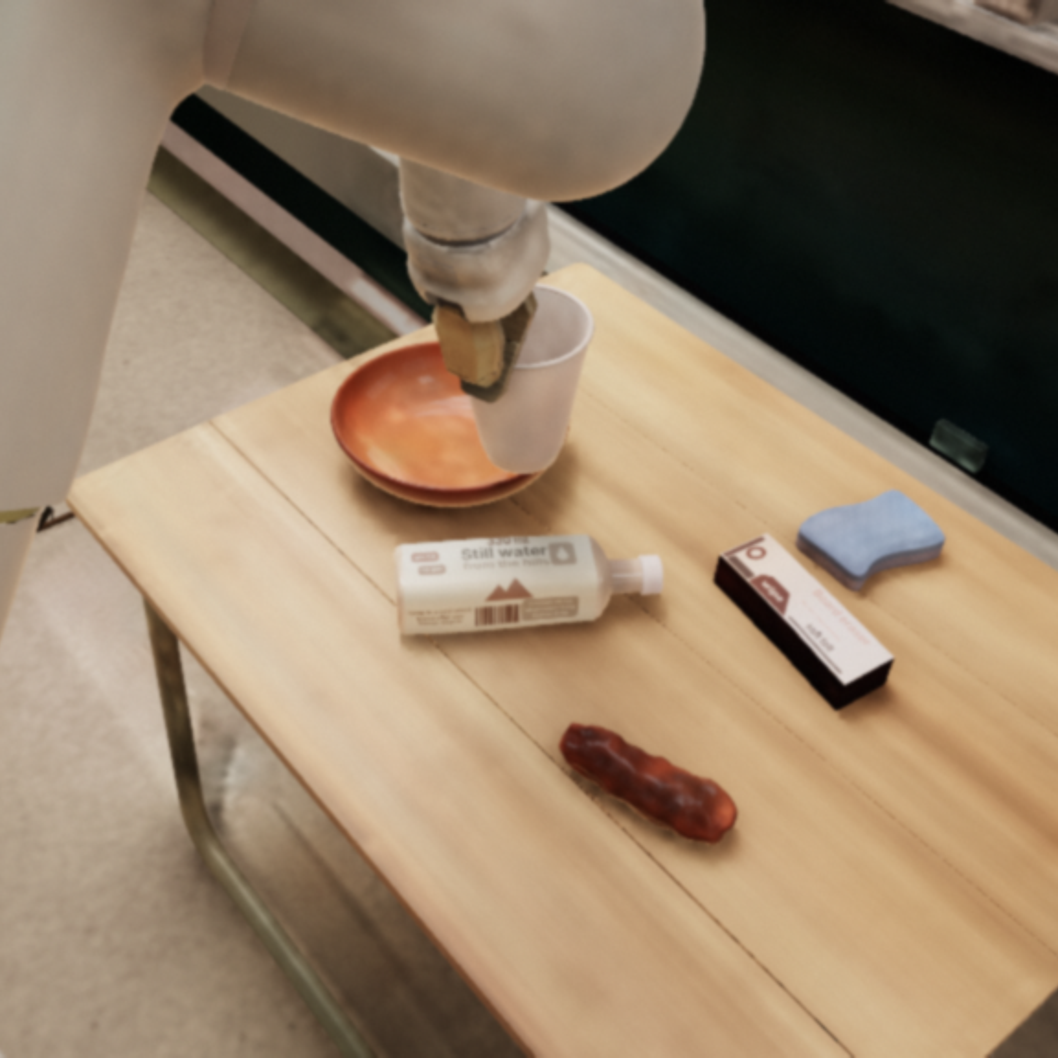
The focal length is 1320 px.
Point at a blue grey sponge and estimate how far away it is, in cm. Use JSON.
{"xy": [864, 551], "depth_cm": 108.1}
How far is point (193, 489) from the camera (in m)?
1.136
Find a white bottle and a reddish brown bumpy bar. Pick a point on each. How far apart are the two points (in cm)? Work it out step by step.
White bottle: pixel (438, 599), depth ≈ 99.6 cm
Reddish brown bumpy bar: pixel (711, 820), depth ≈ 88.2 cm
Gap in the image plane ≈ 23.7 cm
Depth gap = 99.6 − 88.2 = 11.4 cm
Total distance = √(gap in the image plane² + depth gap²) = √(23.7² + 11.4²) = 26.3 cm
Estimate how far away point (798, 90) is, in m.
1.278
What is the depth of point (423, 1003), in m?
1.284
